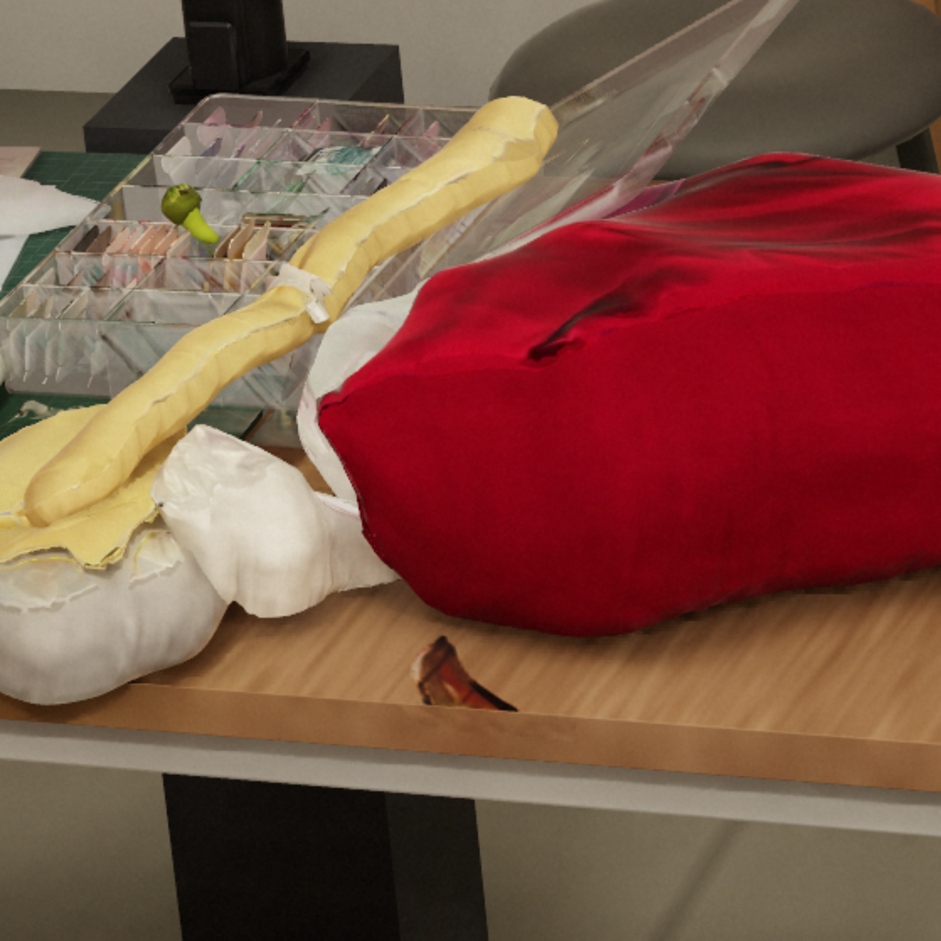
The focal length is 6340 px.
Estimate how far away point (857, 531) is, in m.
2.872
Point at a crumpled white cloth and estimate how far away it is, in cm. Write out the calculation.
Position in the image: (234, 487)
Opposite edges: (154, 475), (354, 589)
Apparent size = √((354 - 154)² + (589 - 475)²) = 230 px
Physical size ≈ 11.1 cm
Depth = focal length × physical size / apparent size = 6340 × 11.1 / 230 = 306.0 cm
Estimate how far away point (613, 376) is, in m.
2.828
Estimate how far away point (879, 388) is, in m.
2.846
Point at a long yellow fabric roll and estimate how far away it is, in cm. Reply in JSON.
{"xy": [483, 174], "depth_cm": 323.1}
